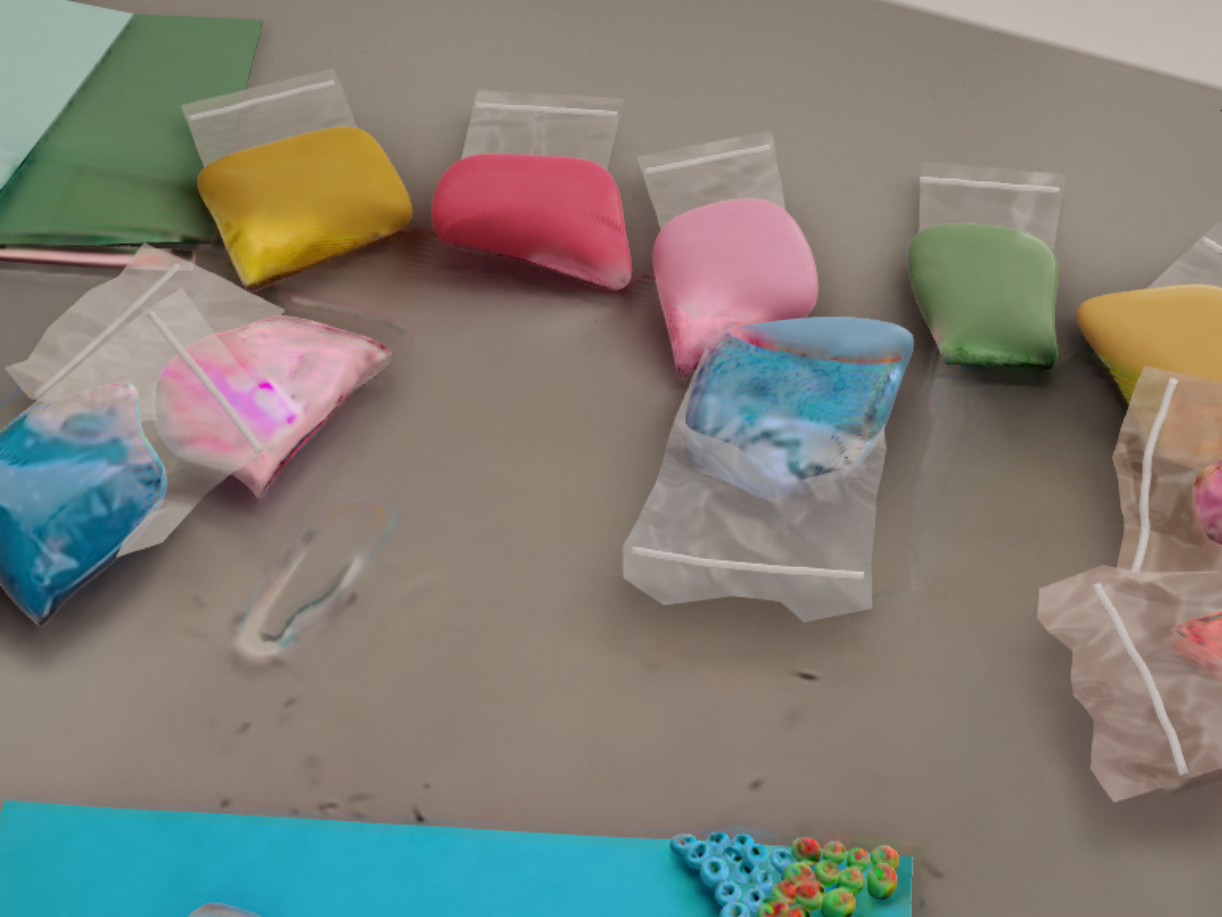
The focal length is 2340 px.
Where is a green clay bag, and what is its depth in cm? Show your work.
Position in the image: (1011, 226)
Edges: (907, 263), (1057, 269)
Span in pixels = √((1057 − 907)² + (269 − 263)²) = 150 px
Real span ≈ 4.1 cm
Distance from the camera = focal length × real span / span in pixels = 2340 × 4.1 / 150 = 64.0 cm
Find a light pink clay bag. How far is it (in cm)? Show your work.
Position in the image: (734, 231)
Edges: (654, 269), (803, 234)
Span in pixels = √((803 − 654)² + (269 − 234)²) = 153 px
Real span ≈ 4.2 cm
Distance from the camera = focal length × real span / span in pixels = 2340 × 4.2 / 153 = 64.2 cm
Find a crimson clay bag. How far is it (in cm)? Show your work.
Position in the image: (552, 159)
Edges: (437, 183), (618, 193)
Span in pixels = √((618 − 437)² + (193 − 183)²) = 181 px
Real span ≈ 5.1 cm
Distance from the camera = focal length × real span / span in pixels = 2340 × 5.1 / 181 = 65.9 cm
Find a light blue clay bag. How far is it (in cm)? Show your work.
Position in the image: (805, 386)
Edges: (667, 445), (879, 480)
Span in pixels = √((879 − 667)² + (480 − 445)²) = 215 px
Real span ≈ 5.5 cm
Distance from the camera = focal length × real span / span in pixels = 2340 × 5.5 / 215 = 59.9 cm
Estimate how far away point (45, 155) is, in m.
0.692
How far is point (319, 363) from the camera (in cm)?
62.2
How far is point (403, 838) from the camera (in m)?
0.541
